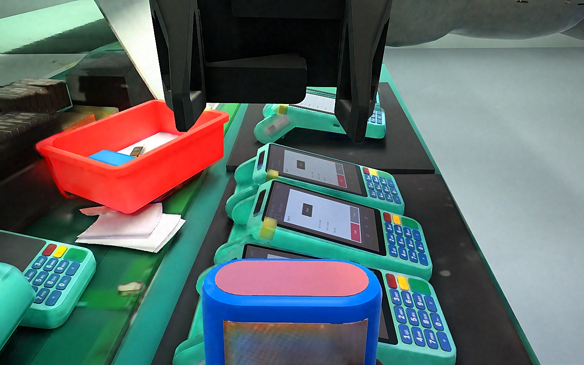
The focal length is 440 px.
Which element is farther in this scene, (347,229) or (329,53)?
(347,229)

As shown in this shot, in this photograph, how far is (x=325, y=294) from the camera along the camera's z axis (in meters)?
0.08

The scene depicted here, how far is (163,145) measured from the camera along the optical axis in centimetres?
43.5

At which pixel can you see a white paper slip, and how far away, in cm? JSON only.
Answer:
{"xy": [164, 226], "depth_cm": 41.9}

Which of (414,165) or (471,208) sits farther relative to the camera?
(471,208)

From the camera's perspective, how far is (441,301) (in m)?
0.33

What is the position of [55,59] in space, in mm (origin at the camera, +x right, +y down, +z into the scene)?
(-563, -293, 1045)

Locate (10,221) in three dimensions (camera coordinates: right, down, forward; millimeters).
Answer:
(-265, 37, 413)

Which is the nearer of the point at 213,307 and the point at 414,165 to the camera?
the point at 213,307

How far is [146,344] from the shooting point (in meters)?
0.31

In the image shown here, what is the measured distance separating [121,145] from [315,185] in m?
0.26

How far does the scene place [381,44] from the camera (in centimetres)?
20.8

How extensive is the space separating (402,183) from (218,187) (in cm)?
21.2

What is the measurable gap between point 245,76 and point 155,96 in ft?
1.24

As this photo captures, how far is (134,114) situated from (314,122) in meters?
0.22

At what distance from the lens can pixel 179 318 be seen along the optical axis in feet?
1.06

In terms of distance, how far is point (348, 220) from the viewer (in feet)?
1.21

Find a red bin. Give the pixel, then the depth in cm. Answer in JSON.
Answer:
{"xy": [96, 177], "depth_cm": 42.2}

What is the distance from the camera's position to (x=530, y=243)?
66.11 inches
